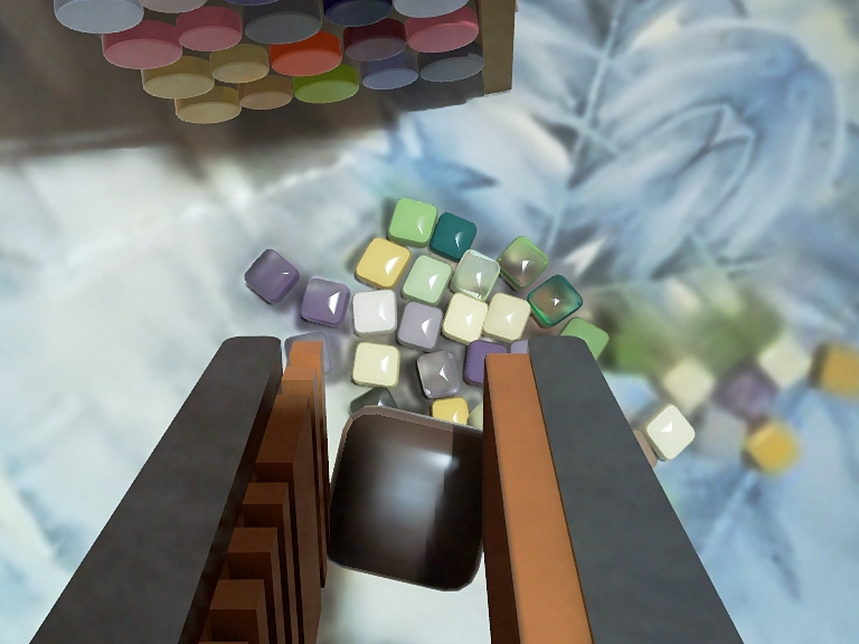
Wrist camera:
1. Tell me how much farther the gripper must advance to line up with the loose purple cube tile located at x=327, y=303.
[A] 111 millimetres
[B] 171 millimetres
B
2. Relative to the hand, does the loose purple cube tile located at x=327, y=303 fall on the left or right?
[A] right
[B] left
B
